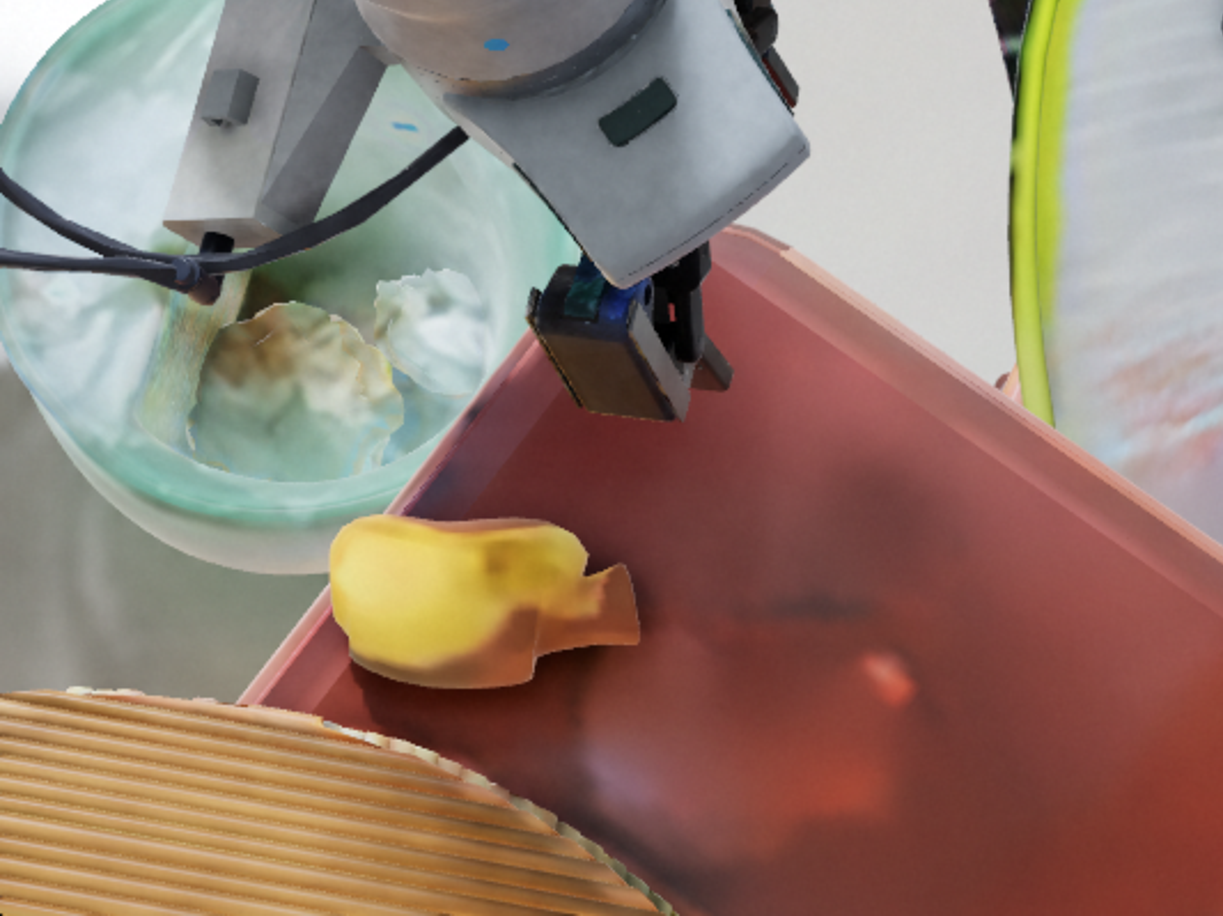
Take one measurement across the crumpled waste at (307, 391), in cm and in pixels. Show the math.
Physical size ≈ 13.6 cm
Endpoints: (188, 418), (481, 352)
Size in pixels = sqrt((481 - 188)^2 + (418 - 352)^2) = 300 px
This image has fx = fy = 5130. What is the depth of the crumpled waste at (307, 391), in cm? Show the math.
Depth = focal length * physical size / size in pixels = 5130 * 13.6 / 300 = 232.6 cm
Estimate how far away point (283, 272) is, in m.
2.374
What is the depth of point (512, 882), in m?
1.566
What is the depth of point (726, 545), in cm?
161.4
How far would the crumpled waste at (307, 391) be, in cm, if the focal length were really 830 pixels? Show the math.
Depth = focal length * physical size / size in pixels = 830 * 13.6 / 300 = 37.6 cm
